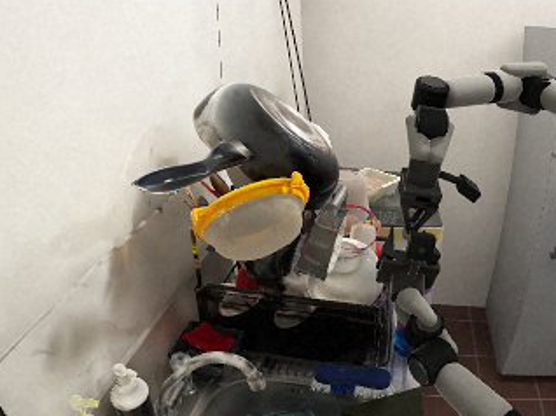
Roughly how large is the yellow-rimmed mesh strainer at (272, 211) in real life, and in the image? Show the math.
True span: about 16.9 cm
Edges: (207, 242), (309, 195)
Apparent span = sqrt((309 - 207)^2 + (242 - 195)^2) = 112 px
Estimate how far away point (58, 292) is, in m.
0.569
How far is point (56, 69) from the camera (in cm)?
53.6
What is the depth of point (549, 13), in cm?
171.0
